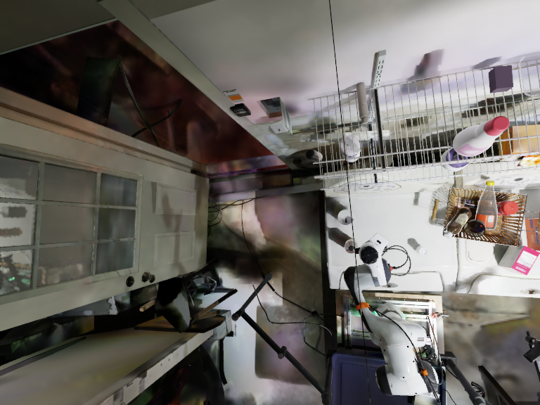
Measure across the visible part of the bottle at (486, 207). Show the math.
Physical size ≈ 22.5 cm
Opposite edges: (486, 185), (486, 229)
Size in the image = 229 − 185 = 44 px
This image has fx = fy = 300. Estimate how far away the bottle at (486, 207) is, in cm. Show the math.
Depth = focal length × physical size / size in the image = 300 × 22.5 / 44 = 153.4 cm
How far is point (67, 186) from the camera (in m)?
1.42
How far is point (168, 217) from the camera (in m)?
2.21
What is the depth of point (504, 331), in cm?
229.2
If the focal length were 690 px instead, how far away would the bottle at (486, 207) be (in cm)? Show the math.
Depth = focal length × physical size / size in the image = 690 × 22.5 / 44 = 352.8 cm
